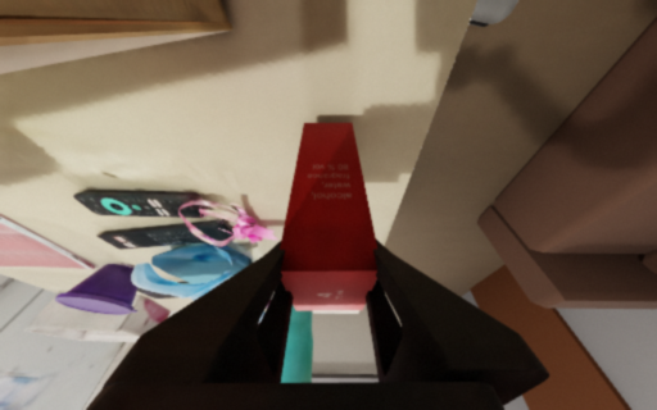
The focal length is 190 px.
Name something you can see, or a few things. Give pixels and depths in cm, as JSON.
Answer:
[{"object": "red box", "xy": [329, 165], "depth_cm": 12.4}, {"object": "pink notebook", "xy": [41, 253], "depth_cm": 38.1}, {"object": "pink ribbon bow", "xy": [244, 229], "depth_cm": 28.1}, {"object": "black remote", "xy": [116, 201], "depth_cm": 25.5}, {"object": "purple lidded container", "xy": [110, 287], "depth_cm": 38.5}]

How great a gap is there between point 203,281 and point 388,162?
1.675ft

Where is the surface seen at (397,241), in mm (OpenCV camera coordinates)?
(632, 337, 1748)

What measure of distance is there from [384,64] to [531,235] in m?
1.46

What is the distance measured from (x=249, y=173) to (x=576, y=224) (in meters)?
1.43

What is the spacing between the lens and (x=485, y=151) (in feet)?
3.55

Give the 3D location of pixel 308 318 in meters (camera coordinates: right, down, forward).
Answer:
(-0.051, 0.288, 0.482)

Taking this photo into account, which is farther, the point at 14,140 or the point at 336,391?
the point at 14,140

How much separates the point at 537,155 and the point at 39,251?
189.5cm

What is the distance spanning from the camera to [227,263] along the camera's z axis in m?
0.41

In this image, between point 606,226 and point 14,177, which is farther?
point 606,226

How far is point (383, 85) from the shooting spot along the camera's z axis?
169 mm

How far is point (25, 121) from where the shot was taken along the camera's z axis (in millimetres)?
195

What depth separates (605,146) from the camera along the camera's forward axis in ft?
2.60

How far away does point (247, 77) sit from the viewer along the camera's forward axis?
16.6cm

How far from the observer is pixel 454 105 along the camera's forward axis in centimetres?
90.9

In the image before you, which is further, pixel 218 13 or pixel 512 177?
pixel 512 177

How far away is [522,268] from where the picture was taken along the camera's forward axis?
112.2 centimetres
